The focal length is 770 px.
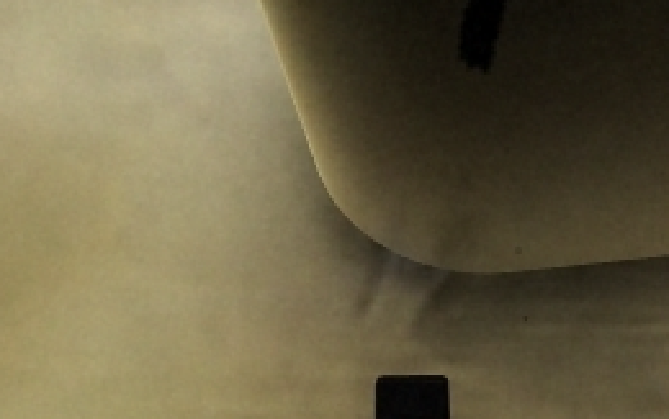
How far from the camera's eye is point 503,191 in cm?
10.4

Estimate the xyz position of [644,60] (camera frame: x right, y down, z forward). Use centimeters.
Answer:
(2.9, -1.4, 6.8)

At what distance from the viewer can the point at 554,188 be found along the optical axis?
10.3 cm

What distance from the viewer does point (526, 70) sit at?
2.77 inches

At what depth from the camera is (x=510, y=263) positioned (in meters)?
0.144

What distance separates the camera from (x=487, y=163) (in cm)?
9.4

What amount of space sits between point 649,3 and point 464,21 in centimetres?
1.5

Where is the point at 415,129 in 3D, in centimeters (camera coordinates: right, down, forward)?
(1.0, -1.0, 9.0)

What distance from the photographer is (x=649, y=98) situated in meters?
0.077

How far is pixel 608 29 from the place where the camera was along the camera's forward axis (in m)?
0.063

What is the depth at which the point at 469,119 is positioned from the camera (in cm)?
8.3

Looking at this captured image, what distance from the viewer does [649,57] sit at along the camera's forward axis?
0.068 metres

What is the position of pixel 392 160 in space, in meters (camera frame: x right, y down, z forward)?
(0.008, -0.007, 0.104)

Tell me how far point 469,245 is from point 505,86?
0.202ft
